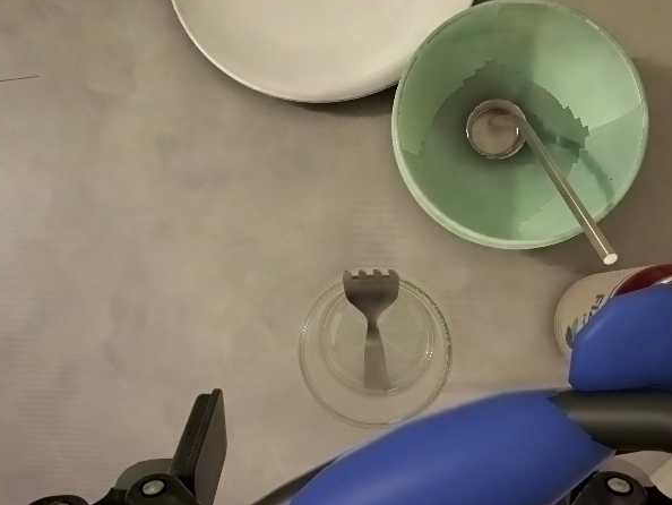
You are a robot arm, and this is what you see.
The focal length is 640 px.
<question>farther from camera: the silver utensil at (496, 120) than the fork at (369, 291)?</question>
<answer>Yes.</answer>
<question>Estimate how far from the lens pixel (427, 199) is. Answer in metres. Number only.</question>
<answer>0.346</answer>
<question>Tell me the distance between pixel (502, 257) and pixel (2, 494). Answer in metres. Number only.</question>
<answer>0.358</answer>
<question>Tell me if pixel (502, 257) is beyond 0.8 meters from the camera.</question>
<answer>No.</answer>
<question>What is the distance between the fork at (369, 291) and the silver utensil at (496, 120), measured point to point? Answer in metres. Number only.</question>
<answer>0.176</answer>
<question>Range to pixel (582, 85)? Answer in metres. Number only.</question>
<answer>0.386</answer>
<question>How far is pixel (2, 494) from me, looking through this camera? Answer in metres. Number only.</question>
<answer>0.422</answer>
